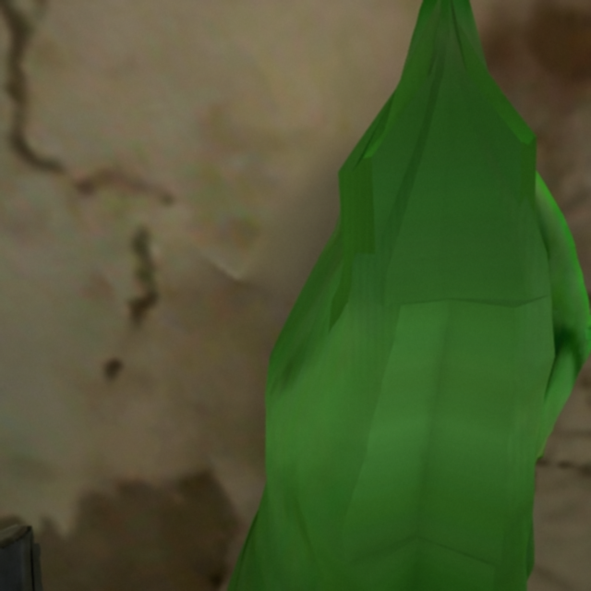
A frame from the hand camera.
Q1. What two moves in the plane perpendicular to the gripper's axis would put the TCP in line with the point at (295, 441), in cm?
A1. 0.7 centimetres to the left / 1.0 centimetres up

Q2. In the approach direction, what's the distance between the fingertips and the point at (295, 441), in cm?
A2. 1.9 centimetres

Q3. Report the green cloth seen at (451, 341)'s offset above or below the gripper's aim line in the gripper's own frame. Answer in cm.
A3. 3.3 centimetres up

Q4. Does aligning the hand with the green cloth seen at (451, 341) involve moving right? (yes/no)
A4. yes

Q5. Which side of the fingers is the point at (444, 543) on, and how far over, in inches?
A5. 0.8 inches to the right

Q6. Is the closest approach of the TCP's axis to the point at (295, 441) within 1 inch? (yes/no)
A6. yes

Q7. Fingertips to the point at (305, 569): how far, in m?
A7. 0.019 metres

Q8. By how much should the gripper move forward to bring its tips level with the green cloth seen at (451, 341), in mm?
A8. 6 millimetres

